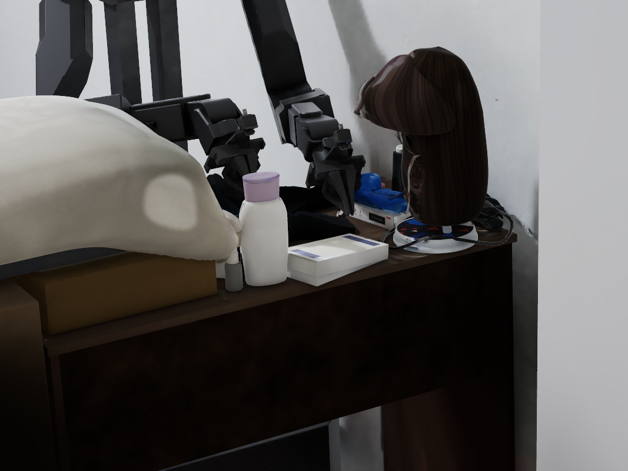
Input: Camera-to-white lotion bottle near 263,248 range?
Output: about 2.61 m
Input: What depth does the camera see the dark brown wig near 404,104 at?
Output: about 2.63 m
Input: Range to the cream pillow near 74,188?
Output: about 2.34 m
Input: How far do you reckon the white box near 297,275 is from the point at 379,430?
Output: about 0.91 m
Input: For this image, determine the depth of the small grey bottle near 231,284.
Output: about 2.61 m
